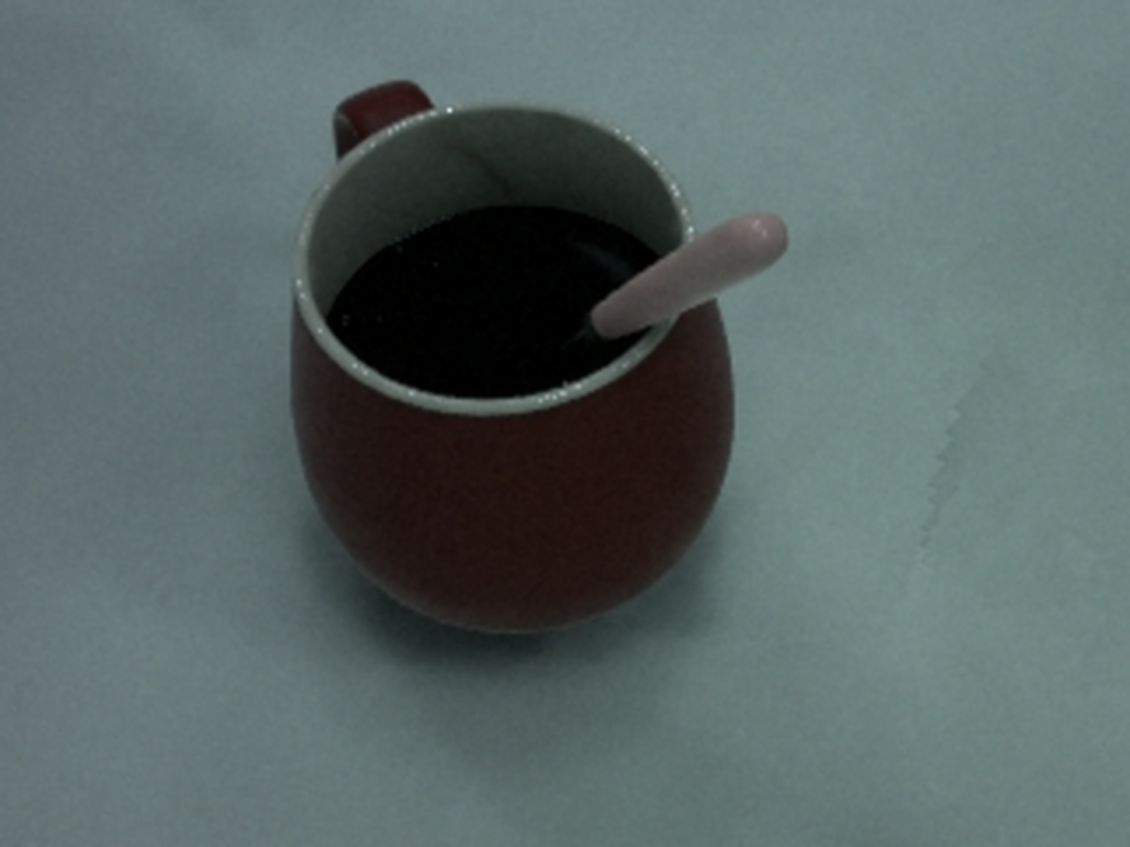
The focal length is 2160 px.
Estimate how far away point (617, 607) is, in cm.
44.8
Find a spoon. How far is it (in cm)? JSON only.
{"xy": [715, 271], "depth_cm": 36.9}
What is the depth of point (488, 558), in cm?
41.5
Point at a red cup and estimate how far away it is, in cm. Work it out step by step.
Position in the image: (439, 278)
Edges: (512, 98), (512, 632)
Apparent size = 632 - 98 = 534 px
Actual size ≈ 10.7 cm
Depth = focal length × actual size / apparent size = 2160 × 10.7 / 534 = 43.3 cm
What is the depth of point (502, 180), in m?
0.452
